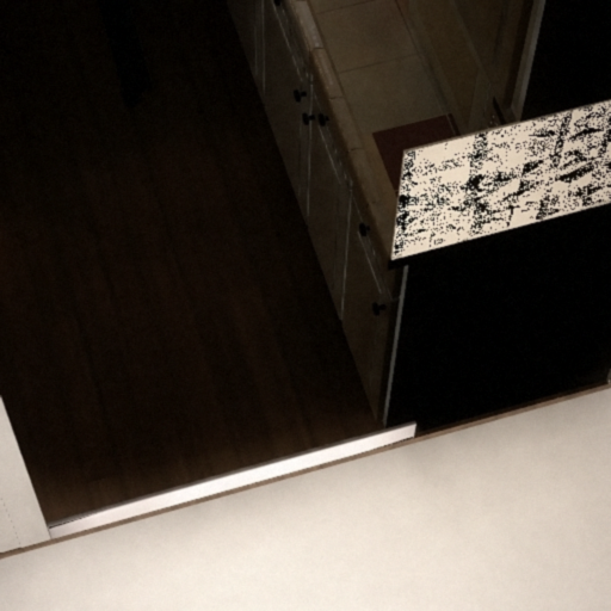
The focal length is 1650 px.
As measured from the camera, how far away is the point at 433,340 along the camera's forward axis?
3467 millimetres

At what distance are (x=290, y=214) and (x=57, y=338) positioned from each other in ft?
2.20

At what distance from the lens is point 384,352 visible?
3.49 metres

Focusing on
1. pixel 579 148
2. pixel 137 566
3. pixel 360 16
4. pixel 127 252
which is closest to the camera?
pixel 579 148

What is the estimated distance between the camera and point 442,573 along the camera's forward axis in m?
3.79

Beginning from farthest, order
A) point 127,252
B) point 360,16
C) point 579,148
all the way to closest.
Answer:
point 127,252
point 360,16
point 579,148

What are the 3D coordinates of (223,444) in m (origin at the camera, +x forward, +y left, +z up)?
(3.897, 0.194, -0.329)

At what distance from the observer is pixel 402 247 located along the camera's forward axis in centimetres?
306.8

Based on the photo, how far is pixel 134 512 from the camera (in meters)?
3.79

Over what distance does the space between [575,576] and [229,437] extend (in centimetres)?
86.8

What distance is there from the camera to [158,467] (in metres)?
3.87

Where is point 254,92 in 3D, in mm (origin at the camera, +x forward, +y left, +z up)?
(4375, 135, 566)

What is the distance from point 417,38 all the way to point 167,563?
133.8 centimetres

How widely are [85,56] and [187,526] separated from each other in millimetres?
1361

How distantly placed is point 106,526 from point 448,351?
0.91 metres

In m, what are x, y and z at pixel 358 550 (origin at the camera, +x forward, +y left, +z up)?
(3.809, -0.123, -0.568)

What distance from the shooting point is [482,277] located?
3275 mm

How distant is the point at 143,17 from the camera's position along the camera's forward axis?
4487mm

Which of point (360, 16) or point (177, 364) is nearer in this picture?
point (360, 16)

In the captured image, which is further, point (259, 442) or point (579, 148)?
point (259, 442)

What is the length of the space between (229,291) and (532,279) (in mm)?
983

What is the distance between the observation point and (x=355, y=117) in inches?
127.46

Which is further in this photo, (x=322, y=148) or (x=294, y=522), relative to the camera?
(x=294, y=522)
